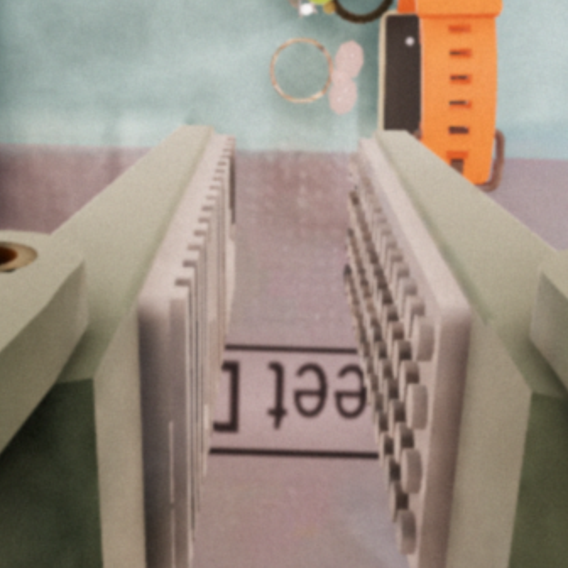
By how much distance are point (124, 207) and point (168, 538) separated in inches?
1.13

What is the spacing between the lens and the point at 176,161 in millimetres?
96

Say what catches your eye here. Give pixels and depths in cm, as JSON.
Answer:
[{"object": "pink ring", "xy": [340, 88], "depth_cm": 25.7}, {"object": "orange smartwatch", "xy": [431, 36], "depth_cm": 20.2}]

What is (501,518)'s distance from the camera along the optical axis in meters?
0.05

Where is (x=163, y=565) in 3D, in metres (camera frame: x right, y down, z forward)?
(-0.009, 0.020, 0.063)

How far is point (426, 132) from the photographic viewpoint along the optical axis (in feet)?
0.67

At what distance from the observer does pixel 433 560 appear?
62 mm

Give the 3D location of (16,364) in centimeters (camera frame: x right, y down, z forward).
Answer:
(-1.1, 0.3, 3.6)

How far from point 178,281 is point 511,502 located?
0.03 m

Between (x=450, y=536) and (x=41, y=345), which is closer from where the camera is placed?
(x=41, y=345)

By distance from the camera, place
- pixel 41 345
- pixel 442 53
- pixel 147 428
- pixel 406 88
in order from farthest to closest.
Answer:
pixel 406 88 → pixel 442 53 → pixel 147 428 → pixel 41 345

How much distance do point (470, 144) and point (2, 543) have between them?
0.18m

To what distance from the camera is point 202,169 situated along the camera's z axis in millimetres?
97

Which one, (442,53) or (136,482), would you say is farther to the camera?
(442,53)

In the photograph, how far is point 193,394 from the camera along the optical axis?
6.5cm

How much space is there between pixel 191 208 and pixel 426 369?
0.03 metres

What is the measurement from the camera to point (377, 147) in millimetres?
112

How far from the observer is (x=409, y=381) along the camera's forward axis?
2.53 inches
